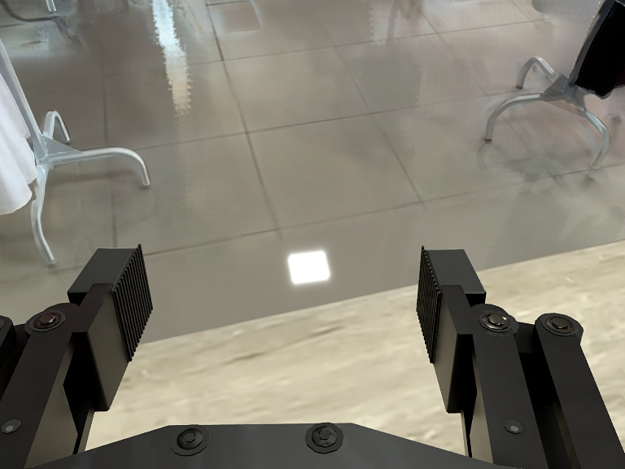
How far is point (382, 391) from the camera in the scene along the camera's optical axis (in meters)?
0.317

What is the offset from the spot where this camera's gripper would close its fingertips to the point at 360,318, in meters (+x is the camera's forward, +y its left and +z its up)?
(0.223, -0.036, -0.043)

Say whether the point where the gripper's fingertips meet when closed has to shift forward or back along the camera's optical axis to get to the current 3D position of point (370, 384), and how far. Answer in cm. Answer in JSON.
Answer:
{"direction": "forward", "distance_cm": 19.5}

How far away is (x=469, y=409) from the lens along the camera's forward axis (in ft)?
0.324

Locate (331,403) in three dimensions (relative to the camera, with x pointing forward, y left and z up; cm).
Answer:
(31.1, -1.0, -9.3)

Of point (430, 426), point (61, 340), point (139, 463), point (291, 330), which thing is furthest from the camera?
point (291, 330)

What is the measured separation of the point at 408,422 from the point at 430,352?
0.210m

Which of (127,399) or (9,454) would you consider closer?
(9,454)

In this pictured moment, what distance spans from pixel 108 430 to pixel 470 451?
10.04 inches

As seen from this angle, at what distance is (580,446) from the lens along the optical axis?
0.239ft

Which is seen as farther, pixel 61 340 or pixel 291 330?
pixel 291 330

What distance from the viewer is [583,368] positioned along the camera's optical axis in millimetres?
85

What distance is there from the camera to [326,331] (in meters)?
0.341

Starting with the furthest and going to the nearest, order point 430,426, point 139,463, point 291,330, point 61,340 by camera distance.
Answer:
point 291,330
point 430,426
point 61,340
point 139,463

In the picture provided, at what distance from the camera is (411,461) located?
0.066 meters

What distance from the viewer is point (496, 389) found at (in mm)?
82

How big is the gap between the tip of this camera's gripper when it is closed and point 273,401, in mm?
205

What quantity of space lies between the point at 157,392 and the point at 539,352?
26.2cm

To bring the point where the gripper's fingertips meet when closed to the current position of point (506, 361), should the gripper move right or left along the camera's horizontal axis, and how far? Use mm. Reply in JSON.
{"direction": "right", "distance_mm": 36}

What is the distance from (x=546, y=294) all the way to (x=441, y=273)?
0.939 feet

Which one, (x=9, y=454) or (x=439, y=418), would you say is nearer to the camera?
(x=9, y=454)

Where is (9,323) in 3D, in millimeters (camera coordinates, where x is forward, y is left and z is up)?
(95, 51, -15)

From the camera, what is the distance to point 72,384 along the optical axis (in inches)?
3.87

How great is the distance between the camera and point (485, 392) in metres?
0.081

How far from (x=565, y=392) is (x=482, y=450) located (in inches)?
0.57

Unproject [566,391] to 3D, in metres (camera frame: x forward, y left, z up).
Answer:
(0.081, -0.037, -0.023)
